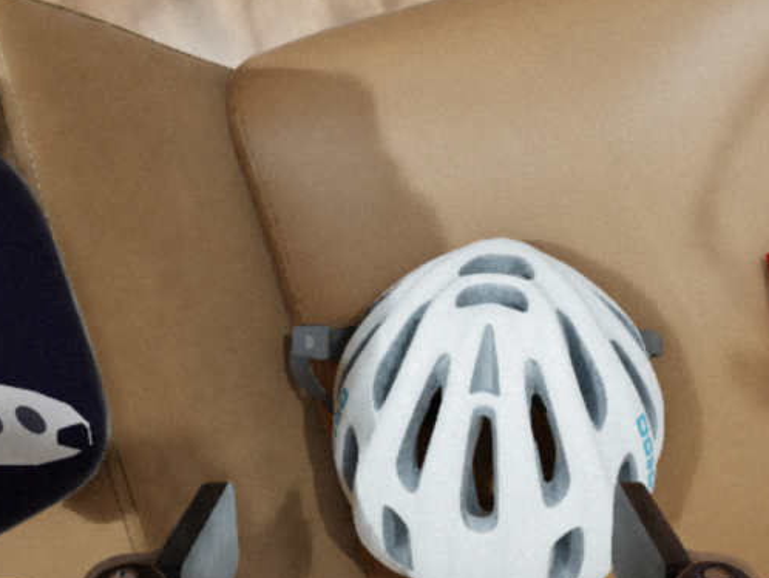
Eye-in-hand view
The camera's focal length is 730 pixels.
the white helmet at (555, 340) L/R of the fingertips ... right
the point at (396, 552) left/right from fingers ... left 1.6 centimetres
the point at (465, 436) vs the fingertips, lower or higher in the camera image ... higher
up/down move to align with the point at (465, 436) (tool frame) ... down 6.5 centimetres
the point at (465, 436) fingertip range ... 22.1 centimetres
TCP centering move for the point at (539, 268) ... right 6.9 centimetres / up 2.0 centimetres
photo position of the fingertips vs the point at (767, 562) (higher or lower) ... higher
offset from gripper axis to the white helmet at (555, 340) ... right 7.1 centimetres / down 1.4 centimetres
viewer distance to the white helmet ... 39.5 centimetres
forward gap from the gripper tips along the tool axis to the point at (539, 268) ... 25.6 centimetres
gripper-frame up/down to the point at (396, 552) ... down 15.7 centimetres
